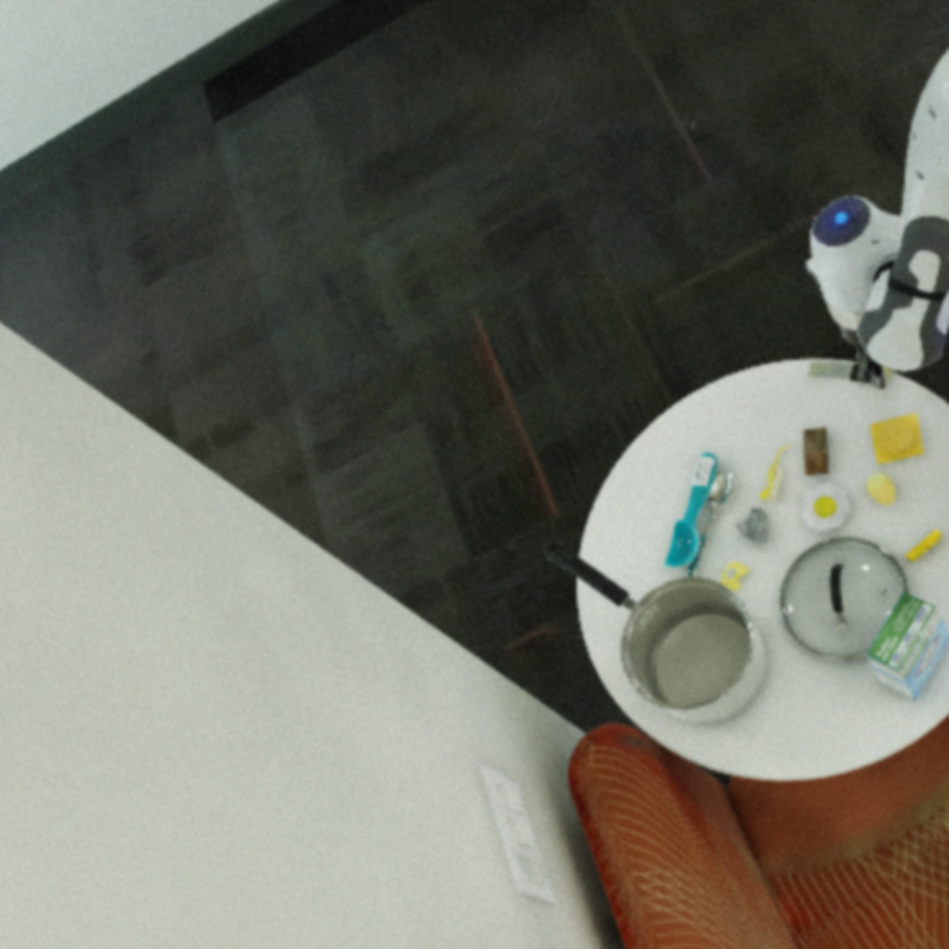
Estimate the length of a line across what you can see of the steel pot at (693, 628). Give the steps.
True span ≈ 14.6 cm
Edges: (620, 642), (714, 580)
Span in pixels = √((714 − 620)² + (642 − 580)²) = 113 px
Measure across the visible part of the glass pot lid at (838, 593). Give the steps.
True span ≈ 16.8 cm
Edges: (802, 647), (873, 543)
Span in pixels = √((873 − 802)² + (647 − 543)²) = 126 px
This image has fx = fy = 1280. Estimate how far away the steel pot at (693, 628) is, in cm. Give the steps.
Distance = focal length × true span ÷ span in pixels = 1280 × 14.6 ÷ 113 = 165.4 cm
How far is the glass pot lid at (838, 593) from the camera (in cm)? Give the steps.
Distance = focal length × true span ÷ span in pixels = 1280 × 16.8 ÷ 126 = 170.7 cm
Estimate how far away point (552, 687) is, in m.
2.57
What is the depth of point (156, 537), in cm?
103.8
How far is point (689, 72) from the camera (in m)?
3.10
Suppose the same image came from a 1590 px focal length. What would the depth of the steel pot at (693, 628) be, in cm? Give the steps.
Distance = focal length × true span ÷ span in pixels = 1590 × 14.6 ÷ 113 = 205.4 cm
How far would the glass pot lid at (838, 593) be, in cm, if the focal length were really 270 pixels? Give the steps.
Distance = focal length × true span ÷ span in pixels = 270 × 16.8 ÷ 126 = 36.0 cm
